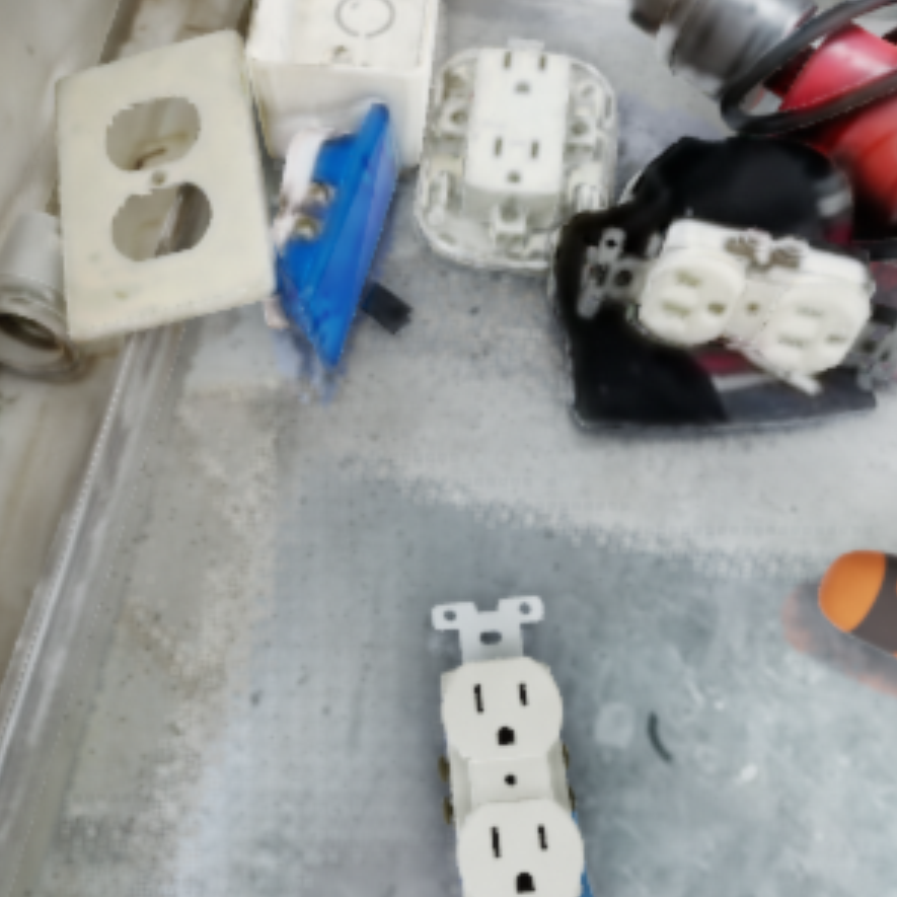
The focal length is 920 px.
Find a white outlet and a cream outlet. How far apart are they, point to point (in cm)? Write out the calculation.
White outlet: at (542, 126), depth: about 32.7 cm
Cream outlet: at (792, 323), depth: about 29.6 cm
Difference in the image plane: about 10.9 cm
Depth difference = 32.7 - 29.6 = 3.1 cm
Straight-line distance = sqrt(difference in the image plane^2 + depth difference^2) = sqrt(10.9^2 + 3.1^2) = 11.3 cm
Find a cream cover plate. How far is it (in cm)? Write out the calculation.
Location: (217, 266)
Edges: (61, 202), (261, 168)
Size in the image = sqrt((261 - 61)^2 + (202 - 168)^2) = 203 px
True size: about 7.1 cm
Depth = focal length * true size / size in the image = 920 * 7.1 / 203 = 32.2 cm
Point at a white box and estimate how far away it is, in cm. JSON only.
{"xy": [332, 31], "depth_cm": 36.4}
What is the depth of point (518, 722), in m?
0.257
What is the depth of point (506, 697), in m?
0.259
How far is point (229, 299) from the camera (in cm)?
29.4
